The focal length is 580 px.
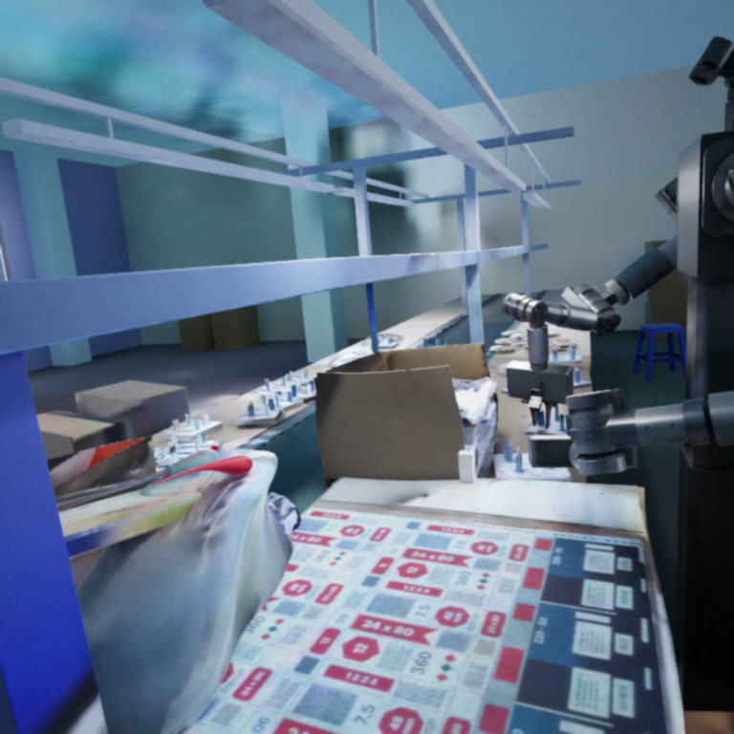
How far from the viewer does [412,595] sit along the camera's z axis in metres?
0.775

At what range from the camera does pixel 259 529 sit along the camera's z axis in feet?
2.636

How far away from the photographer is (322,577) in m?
0.839

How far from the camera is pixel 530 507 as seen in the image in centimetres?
101.9

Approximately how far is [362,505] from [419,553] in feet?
0.731

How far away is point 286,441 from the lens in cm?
166.5

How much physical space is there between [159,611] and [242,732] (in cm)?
14.6

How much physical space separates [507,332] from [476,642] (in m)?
2.592

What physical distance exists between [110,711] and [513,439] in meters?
1.112

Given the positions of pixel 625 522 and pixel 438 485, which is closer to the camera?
pixel 625 522

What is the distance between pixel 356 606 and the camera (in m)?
0.761

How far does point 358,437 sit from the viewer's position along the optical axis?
1.207 meters

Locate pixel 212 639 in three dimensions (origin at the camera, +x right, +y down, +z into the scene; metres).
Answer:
(-0.163, 0.288, 0.608)

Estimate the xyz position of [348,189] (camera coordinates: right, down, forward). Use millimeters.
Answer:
(-93, -882, 2864)

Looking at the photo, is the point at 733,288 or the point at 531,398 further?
the point at 531,398

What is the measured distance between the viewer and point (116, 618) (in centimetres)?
60.6

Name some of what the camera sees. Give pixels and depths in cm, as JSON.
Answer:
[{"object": "large open brown cardboard box", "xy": [392, 398], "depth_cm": 117.0}, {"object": "light blue post", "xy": [476, 313], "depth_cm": 233.2}, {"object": "white rectangular slab", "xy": [456, 496], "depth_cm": 108.9}, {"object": "pegged square plate", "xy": [262, 413], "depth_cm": 189.8}]

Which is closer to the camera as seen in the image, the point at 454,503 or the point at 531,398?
the point at 454,503
